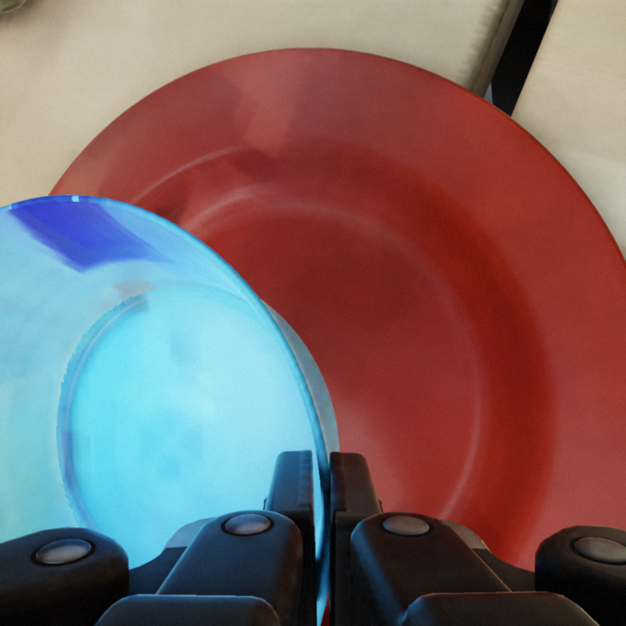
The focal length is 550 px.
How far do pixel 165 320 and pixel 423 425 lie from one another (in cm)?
10.3

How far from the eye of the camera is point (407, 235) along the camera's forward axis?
0.202 metres

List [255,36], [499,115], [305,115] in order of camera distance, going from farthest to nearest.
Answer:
1. [255,36]
2. [305,115]
3. [499,115]

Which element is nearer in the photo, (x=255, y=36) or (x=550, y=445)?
(x=550, y=445)

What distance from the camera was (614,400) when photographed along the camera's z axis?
0.166 m

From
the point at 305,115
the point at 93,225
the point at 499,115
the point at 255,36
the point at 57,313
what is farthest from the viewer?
the point at 255,36

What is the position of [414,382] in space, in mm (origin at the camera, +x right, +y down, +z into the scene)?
(38, 26, 203)

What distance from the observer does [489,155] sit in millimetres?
176

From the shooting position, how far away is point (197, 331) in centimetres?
15.2

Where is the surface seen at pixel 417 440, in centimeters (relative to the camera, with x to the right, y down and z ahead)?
(3.9, 4.7, 20.3)

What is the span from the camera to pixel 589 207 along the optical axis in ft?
0.541

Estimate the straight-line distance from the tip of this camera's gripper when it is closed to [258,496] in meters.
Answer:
0.047

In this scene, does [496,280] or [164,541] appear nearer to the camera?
[164,541]

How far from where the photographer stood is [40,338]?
154mm

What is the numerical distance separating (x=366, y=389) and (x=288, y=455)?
4.53 inches

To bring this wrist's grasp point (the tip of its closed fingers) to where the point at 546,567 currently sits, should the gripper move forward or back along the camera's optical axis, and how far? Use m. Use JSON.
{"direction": "back", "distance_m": 0.051}

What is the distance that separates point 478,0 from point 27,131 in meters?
0.217

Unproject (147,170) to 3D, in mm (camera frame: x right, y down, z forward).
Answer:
(-68, -58, 223)

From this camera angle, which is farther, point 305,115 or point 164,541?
point 305,115

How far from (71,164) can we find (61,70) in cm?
6.9

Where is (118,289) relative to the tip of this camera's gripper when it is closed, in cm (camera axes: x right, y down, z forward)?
(-5.6, -4.2, 5.0)

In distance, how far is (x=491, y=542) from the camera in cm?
18.7

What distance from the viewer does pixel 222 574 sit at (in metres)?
0.049

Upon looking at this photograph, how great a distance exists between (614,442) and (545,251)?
0.062 m

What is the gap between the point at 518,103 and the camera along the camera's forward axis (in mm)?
200

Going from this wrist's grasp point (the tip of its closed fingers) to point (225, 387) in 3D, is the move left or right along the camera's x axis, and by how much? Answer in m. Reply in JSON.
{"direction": "left", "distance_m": 0.025}

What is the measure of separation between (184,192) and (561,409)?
0.536 feet
